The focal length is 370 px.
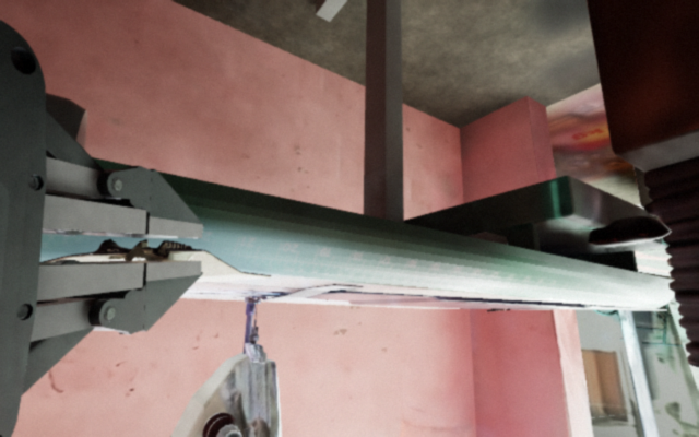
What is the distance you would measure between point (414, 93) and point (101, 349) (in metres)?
1.161

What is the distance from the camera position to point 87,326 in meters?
0.105

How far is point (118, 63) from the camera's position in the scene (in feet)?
2.778

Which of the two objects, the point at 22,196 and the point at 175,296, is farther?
the point at 175,296

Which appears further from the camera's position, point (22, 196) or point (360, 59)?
point (360, 59)

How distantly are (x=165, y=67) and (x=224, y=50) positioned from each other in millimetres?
171

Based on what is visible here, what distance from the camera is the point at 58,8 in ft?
2.626

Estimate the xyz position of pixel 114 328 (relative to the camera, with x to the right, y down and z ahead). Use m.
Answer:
(-0.070, 0.032, 0.109)

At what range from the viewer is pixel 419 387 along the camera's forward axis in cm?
115.9

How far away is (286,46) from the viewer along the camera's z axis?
1099 millimetres

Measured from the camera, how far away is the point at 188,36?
0.954 m

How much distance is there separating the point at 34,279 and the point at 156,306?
2.45 inches

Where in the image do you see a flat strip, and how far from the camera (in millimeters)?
(305, 291), 316 millimeters

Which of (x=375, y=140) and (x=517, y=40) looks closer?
(x=375, y=140)

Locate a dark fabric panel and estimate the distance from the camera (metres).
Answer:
(528, 304), 0.428 metres

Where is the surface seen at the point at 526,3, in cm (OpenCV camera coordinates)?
(44.5, -53.8, 92.9)

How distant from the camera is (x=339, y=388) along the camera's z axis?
1.001 meters

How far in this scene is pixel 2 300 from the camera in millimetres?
65

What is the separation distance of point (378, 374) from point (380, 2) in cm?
94.1
